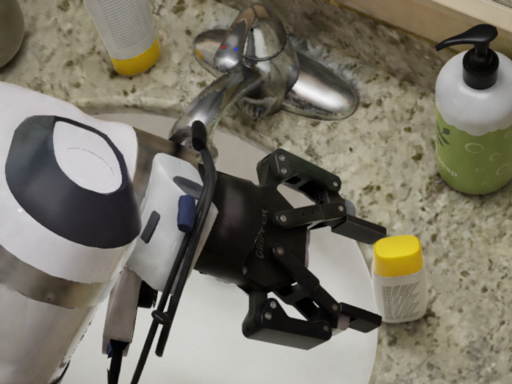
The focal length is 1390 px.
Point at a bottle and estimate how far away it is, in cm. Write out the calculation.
Location: (410, 296)
Opposite edges: (373, 293), (427, 287)
Apparent span = sqrt((427 - 373)^2 + (293 - 287)^2) = 54 px
Physical span ≈ 4.1 cm
Distance = focal length * physical span / apparent span = 1390 * 4.1 / 54 = 105.5 cm
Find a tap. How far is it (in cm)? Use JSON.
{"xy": [253, 23], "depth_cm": 109.0}
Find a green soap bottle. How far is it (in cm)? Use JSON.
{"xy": [471, 115], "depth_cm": 103.2}
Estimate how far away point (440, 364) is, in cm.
107.0
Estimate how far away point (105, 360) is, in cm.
125.2
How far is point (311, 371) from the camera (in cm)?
122.2
